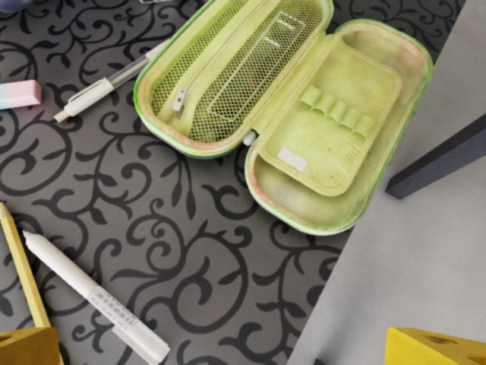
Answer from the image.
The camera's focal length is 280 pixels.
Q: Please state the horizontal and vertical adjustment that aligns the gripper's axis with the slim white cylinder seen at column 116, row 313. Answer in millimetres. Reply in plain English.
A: To center the slim white cylinder seen at column 116, row 313 on the tool axis, the gripper moves 78 millimetres left and 60 millimetres down.
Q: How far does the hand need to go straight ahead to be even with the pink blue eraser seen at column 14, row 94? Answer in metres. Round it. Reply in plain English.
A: To be level with the pink blue eraser seen at column 14, row 94, the gripper must still advance 0.18 metres.
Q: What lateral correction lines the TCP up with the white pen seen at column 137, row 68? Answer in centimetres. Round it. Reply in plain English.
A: Measured left/right from the fingertips, the white pen seen at column 137, row 68 sits 9 centimetres left.
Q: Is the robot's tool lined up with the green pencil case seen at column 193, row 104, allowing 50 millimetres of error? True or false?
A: false
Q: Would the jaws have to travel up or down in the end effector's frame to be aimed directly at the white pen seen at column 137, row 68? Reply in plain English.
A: To aim directly at the white pen seen at column 137, row 68, the end effector must shift, in its own frame, up.
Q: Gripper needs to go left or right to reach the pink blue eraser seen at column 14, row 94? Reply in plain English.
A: Relative to the end effector, the pink blue eraser seen at column 14, row 94 falls on the left.
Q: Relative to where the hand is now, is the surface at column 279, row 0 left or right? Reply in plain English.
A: To bring the tool in line with the surface at column 279, row 0, nudge it right.
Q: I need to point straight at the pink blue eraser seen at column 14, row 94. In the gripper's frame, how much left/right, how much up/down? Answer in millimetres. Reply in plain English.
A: The sideways and vertical offset from the gripper's axis to the pink blue eraser seen at column 14, row 94 is 193 millimetres left and 92 millimetres up.
